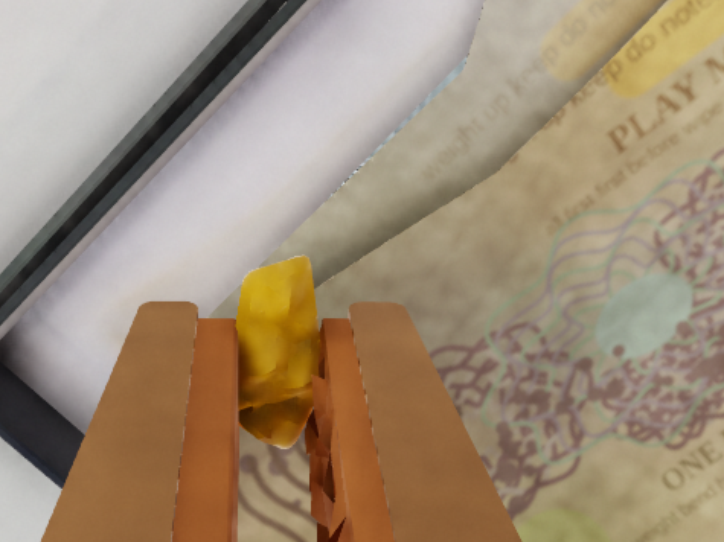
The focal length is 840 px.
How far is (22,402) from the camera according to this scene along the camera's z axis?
115mm

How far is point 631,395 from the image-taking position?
118mm

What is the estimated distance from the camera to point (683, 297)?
0.383 feet

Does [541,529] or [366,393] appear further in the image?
[541,529]

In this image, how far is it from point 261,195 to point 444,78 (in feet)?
0.095

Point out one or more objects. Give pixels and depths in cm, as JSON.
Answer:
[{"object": "yellow tape scrap", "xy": [267, 294], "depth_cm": 5.8}]

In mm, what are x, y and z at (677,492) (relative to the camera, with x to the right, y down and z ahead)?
(44, 31, 118)

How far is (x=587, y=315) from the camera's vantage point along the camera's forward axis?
11.6cm

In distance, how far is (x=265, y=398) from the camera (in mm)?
61

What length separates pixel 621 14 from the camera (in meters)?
0.112

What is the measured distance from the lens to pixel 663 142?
0.365 ft

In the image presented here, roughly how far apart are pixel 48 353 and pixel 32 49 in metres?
0.042

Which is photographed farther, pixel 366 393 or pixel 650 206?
pixel 650 206

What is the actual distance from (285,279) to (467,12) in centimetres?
6.9

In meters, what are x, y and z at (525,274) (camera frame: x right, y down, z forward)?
(0.021, 0.001, 0.114)

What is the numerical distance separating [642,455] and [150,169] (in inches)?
3.04

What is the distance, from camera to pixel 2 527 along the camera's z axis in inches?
4.94
